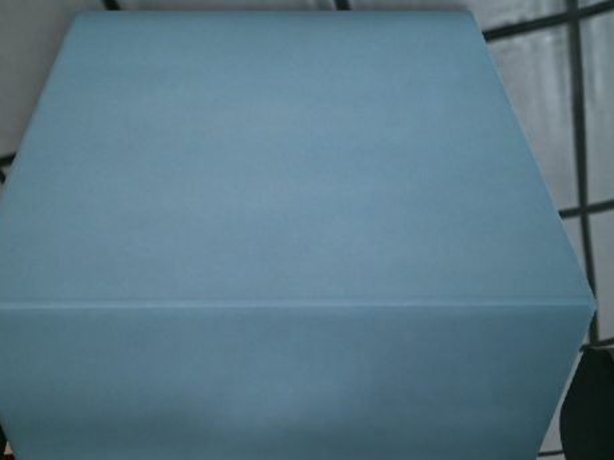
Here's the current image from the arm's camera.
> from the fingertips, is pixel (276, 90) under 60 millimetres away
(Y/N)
Y.
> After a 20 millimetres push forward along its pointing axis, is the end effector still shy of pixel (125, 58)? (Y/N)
Y.
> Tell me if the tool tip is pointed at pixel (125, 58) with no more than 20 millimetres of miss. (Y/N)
N.
